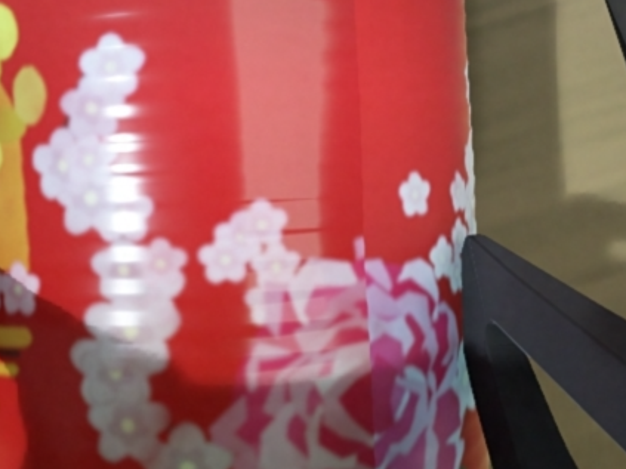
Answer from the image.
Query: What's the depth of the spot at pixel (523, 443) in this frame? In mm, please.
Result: About 108 millimeters.
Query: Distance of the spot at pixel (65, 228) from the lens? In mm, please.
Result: About 97 millimeters.
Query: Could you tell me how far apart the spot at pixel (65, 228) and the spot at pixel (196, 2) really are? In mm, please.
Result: About 37 millimeters.
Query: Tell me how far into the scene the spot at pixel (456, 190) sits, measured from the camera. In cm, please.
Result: About 12.1 centimeters.
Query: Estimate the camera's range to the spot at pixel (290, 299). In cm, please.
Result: About 9.9 centimeters.
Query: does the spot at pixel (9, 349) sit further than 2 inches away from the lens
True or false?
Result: True.
